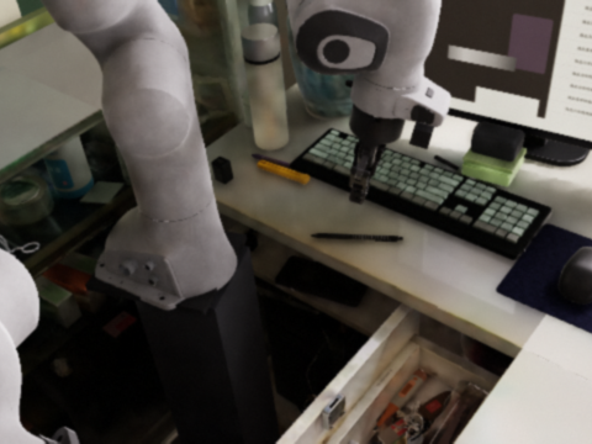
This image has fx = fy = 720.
1. Tell me the distance from the camera to the keyboard located at (484, 213). Don't use digits.
one thousand one hundred fifty-four millimetres
2. Straight-line distance, the black pen located at (376, 239) to the cream flask located at (269, 122)? Don't use digits.
three hundred twenty-one millimetres
3. Estimate the extra distance from the camera to the cream flask located at (269, 122) compared with the spot at (503, 25). Don't use digits.
one hundred seventy-seven millimetres
4. What's the length of the vector from the spot at (408, 200) to the keyboard located at (484, 213)? Don't use digits.
one hundred twenty-one millimetres
5. Give me the direct distance from the spot at (194, 301) to the spot at (452, 201). Don't use digits.
four hundred forty-six millimetres
6. For this image, determine the depth of the black pen located at (376, 239). Don't use digits.
one thousand one hundred forty-two millimetres
7. What depth does the camera see the spot at (389, 168) at? Don't use digits.
one thousand two hundred fifty-seven millimetres
8. depth of the spot at (194, 301)
Don't use digits.
one thousand sixty-four millimetres
